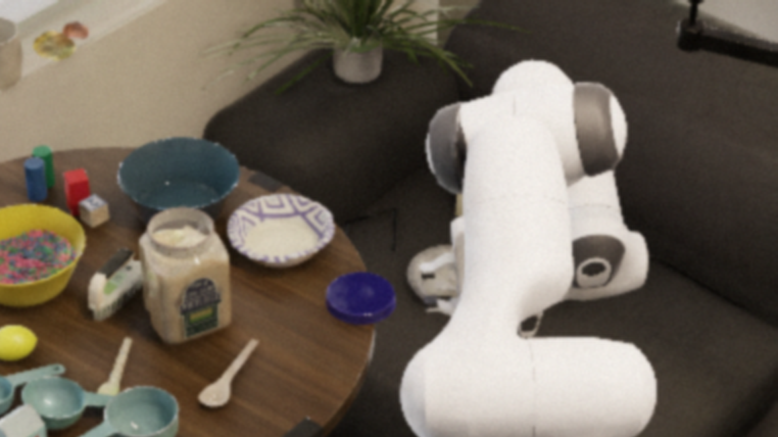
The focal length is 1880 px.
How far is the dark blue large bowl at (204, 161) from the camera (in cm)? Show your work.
True span ≈ 17.1 cm
Opposite edges: (119, 182), (239, 178)
Span in the image = sqrt((239 - 119)^2 + (182 - 178)^2) = 120 px
Depth = focal length * true span / span in the image = 1880 * 17.1 / 120 = 267.9 cm
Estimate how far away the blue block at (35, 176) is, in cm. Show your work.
True span ≈ 6.6 cm
Opposite edges: (33, 157), (38, 201)
Span in the image = sqrt((38 - 33)^2 + (201 - 157)^2) = 44 px
Depth = focal length * true span / span in the image = 1880 * 6.6 / 44 = 282.0 cm
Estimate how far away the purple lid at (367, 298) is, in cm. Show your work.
True span ≈ 9.4 cm
Opposite edges: (325, 298), (395, 298)
Span in the image = 395 - 325 = 70 px
Depth = focal length * true span / span in the image = 1880 * 9.4 / 70 = 252.5 cm
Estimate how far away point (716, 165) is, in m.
3.497
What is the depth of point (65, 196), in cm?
275.4
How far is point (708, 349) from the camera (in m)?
3.431
